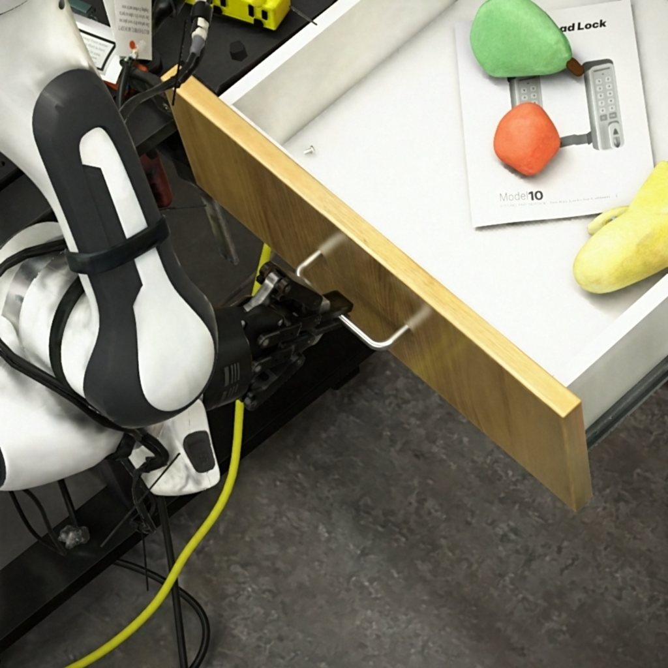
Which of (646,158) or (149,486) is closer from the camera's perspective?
(149,486)

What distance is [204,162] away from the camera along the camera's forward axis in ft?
6.408

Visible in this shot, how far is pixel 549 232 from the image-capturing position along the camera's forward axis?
1907 mm

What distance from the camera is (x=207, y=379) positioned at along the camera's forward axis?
156.8 cm

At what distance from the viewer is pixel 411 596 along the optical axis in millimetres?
2550

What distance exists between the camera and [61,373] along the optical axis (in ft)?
5.133

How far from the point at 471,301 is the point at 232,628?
2.594 ft

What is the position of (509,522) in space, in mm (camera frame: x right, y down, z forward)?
(191, 205, 2578)

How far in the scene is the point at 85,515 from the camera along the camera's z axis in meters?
2.563

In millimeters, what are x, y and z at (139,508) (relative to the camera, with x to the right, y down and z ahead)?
(-143, 128, 1740)

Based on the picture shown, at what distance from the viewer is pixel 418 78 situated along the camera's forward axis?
2.006 meters

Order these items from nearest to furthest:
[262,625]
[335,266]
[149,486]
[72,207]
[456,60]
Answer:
1. [72,207]
2. [149,486]
3. [335,266]
4. [456,60]
5. [262,625]

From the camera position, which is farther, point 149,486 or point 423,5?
point 423,5

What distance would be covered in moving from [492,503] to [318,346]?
10.19 inches

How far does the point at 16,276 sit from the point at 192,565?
3.490 feet

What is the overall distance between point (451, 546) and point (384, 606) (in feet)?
0.326

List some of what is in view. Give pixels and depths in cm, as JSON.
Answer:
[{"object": "orange-red toy", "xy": [527, 136], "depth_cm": 189.3}, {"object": "green toy", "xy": [495, 25], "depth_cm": 194.7}]

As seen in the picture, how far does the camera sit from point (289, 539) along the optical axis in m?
2.607
